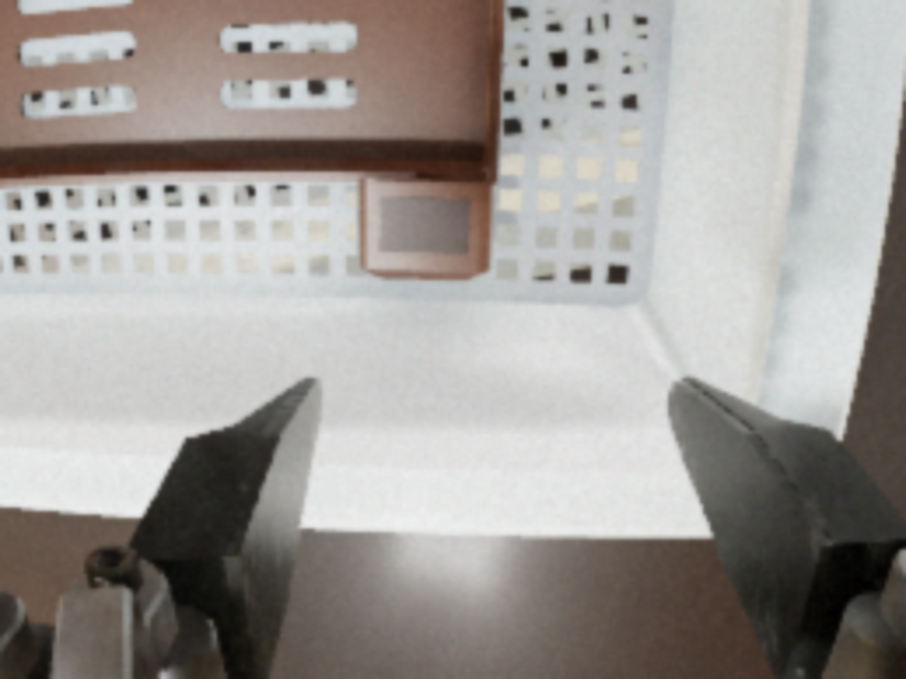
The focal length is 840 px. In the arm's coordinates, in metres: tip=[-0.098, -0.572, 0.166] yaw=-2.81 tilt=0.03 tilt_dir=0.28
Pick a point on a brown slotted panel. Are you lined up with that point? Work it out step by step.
Brown slotted panel: pixel (176, 124)
Where the gripper would land: (485, 268)
Gap right in the picture: about -0.085 m
Gap up in the picture: about 0.036 m
Picture right, in the arm's axes = (cos(yaw), sin(yaw)) = (cos(-2.81), sin(-2.81)) = (-0.946, -0.326)
Picture up, in the arm's axes = (-sin(yaw), cos(yaw)) = (0.326, -0.946)
Move = gap right * picture right + gap up * picture up = -0.085 * (-0.946, -0.326) + 0.036 * (0.326, -0.946) = (0.092, -0.006) m
Goal = tip + move = (-0.098, -0.572) + (0.092, -0.006) = (-0.006, -0.578) m
Length of the move = sqrt(0.092^2 + (-0.006)^2) = 0.092 m
Lined up (within 0.02 m)? 0.092 >= 0.02, so no
